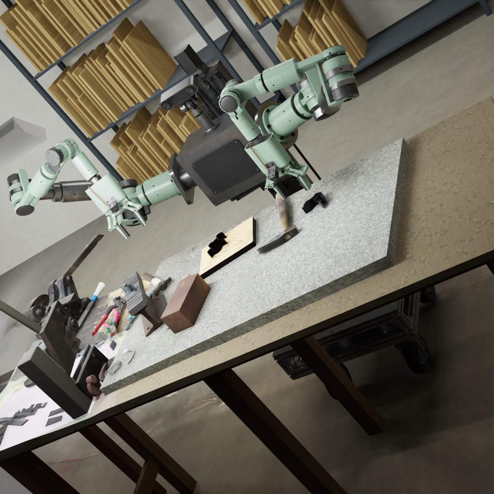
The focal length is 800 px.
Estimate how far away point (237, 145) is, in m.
2.619
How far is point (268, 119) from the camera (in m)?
2.581
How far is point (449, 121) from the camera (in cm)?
226.3
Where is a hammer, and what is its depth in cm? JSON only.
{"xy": [286, 230], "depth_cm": 225.7}
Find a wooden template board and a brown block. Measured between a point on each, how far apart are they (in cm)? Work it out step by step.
Wooden template board: pixel (247, 230), depth ≈ 244.4 cm
Brown block: pixel (191, 296), depth ≈ 226.3 cm
Gap in the image plane ≈ 24.8 cm
Depth gap = 244.4 − 226.3 = 18.1 cm
Distance = √(gap in the image plane² + depth gap²) = √(24.8² + 18.1²) = 30.7 cm
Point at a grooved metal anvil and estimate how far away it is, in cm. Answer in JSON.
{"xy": [136, 303], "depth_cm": 230.5}
